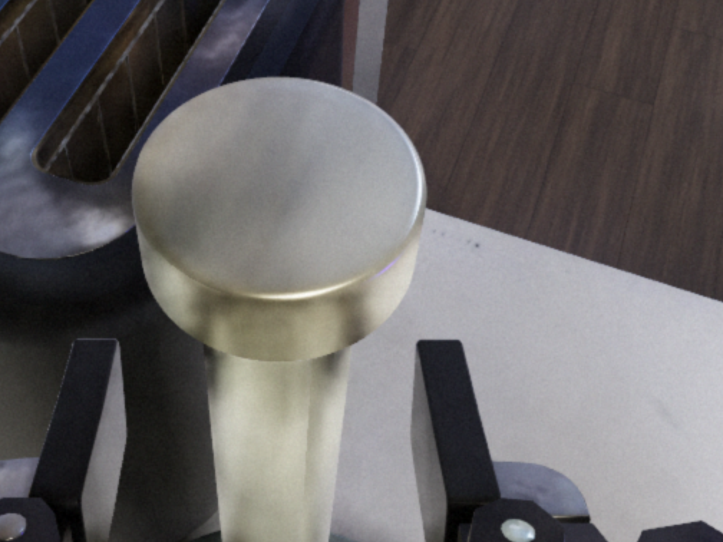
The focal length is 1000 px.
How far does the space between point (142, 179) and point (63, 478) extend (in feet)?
0.143

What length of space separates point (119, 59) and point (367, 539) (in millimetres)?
233

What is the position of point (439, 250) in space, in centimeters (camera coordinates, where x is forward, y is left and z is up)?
(54.1, -4.1, 1.2)

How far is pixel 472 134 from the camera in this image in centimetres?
184.8

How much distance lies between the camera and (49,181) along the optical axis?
0.306 m

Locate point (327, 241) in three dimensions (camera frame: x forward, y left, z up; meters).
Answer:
(0.113, 0.004, 0.003)

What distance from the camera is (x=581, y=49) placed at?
6.572 feet

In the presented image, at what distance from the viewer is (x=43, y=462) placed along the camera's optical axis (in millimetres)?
135

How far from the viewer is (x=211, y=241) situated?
111 millimetres

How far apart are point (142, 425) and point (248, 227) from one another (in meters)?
0.249

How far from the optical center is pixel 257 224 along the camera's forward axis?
113 millimetres

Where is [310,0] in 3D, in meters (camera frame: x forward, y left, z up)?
(0.369, 0.019, 0.102)

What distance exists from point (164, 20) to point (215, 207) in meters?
0.293

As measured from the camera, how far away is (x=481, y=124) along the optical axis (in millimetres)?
1865

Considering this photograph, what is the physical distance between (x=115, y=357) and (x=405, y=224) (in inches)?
2.54

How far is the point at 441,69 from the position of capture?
1.944 meters

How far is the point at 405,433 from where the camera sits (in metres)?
0.477

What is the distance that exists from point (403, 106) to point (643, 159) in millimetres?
442
